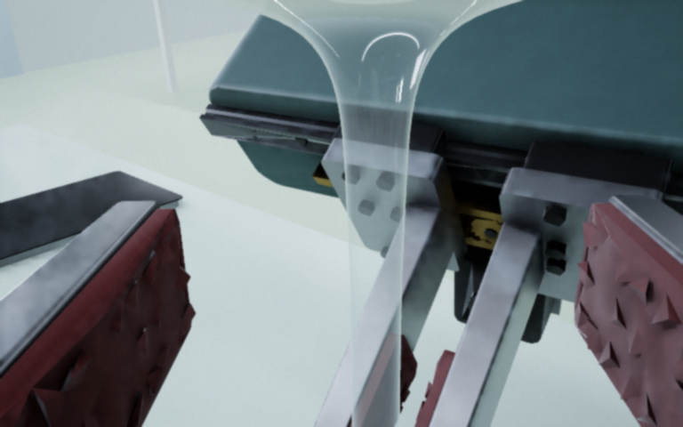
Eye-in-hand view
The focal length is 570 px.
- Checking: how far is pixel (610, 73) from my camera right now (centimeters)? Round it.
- approximately 11 cm
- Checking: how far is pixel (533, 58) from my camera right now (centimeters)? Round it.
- approximately 11 cm
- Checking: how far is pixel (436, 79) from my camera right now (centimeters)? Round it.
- approximately 12 cm
